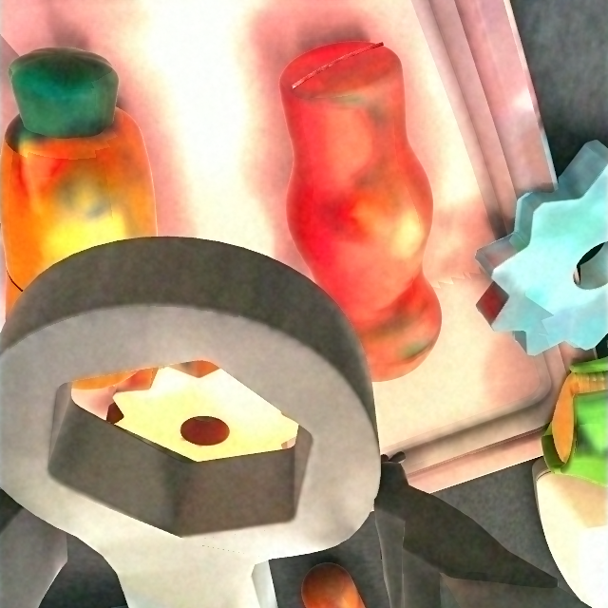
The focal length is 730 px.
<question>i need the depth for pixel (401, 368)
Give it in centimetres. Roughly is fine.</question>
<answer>It's 15 cm away.</answer>
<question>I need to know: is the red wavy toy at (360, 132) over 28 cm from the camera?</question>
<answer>No</answer>
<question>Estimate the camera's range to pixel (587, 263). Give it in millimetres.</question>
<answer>Depth: 168 mm.</answer>
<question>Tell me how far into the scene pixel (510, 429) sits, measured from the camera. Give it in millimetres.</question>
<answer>Somewhere near 206 mm.</answer>
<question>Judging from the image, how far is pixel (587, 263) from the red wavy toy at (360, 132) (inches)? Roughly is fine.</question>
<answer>Somewhere around 3 in.</answer>
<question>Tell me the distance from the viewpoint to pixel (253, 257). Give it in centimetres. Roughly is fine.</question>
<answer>It's roughly 7 cm from the lens.</answer>
